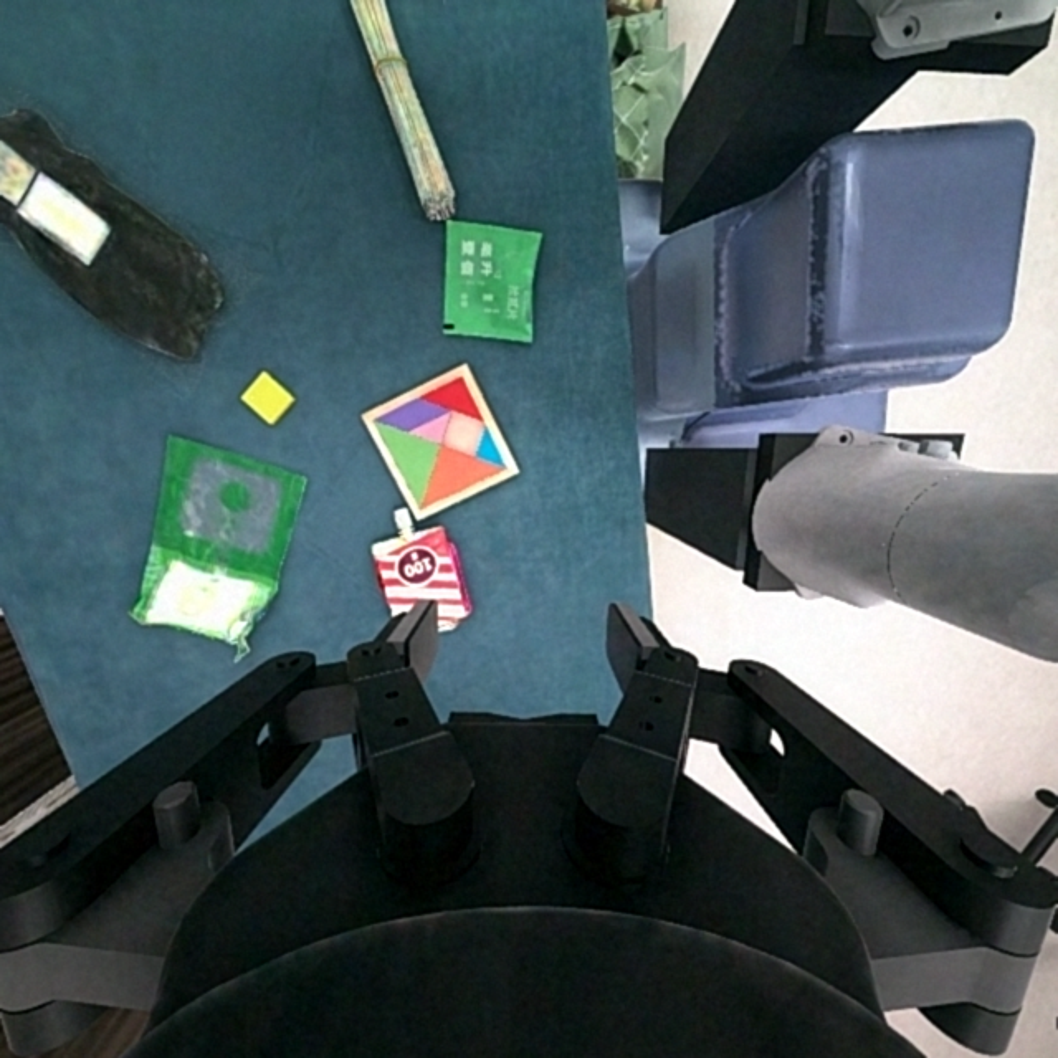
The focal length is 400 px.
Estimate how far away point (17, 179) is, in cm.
32.9
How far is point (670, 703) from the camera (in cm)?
7.8
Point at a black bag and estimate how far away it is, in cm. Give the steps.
Position in the image: (114, 283)
Edge pixels: (54, 295), (140, 182)
Size in pixels = sqrt((140 - 54)^2 + (295 - 182)^2) = 142 px
Actual size ≈ 12.8 cm
Distance from the camera = focal length * actual size / size in pixels = 400 * 12.8 / 142 = 36.1 cm
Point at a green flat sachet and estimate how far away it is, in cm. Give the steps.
Position in the image: (483, 305)
Edge pixels: (446, 277), (532, 285)
Size in pixels = sqrt((532 - 446)^2 + (285 - 277)^2) = 86 px
Actual size ≈ 8.3 cm
Distance from the camera = focal length * actual size / size in pixels = 400 * 8.3 / 86 = 38.6 cm
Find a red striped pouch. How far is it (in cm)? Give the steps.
Position in the image: (419, 567)
Edge pixels: (381, 590), (459, 570)
Size in pixels = sqrt((459 - 381)^2 + (590 - 570)^2) = 81 px
Actual size ≈ 8.1 cm
Distance from the camera = focal length * actual size / size in pixels = 400 * 8.1 / 81 = 40.0 cm
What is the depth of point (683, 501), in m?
0.598
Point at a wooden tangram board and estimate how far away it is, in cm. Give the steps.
Position in the image: (467, 432)
Edge pixels: (413, 388), (467, 497)
Size in pixels = sqrt((467 - 413)^2 + (497 - 388)^2) = 122 px
Actual size ≈ 11.9 cm
Distance from the camera = focal length * actual size / size in pixels = 400 * 11.9 / 122 = 39.0 cm
